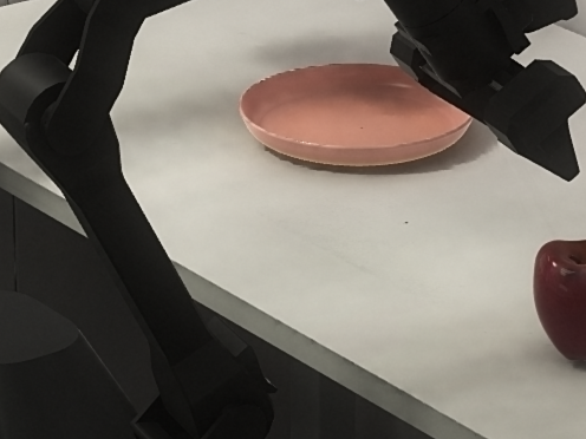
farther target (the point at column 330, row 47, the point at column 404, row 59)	point at column 330, row 47
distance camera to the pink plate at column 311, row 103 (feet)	9.1
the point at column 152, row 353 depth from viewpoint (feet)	7.2
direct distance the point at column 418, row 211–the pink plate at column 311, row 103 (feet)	0.8
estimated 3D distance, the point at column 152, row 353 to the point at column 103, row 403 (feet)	0.6
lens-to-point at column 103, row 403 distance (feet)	7.7
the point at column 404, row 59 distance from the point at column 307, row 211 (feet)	1.1
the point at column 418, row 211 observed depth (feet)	8.4
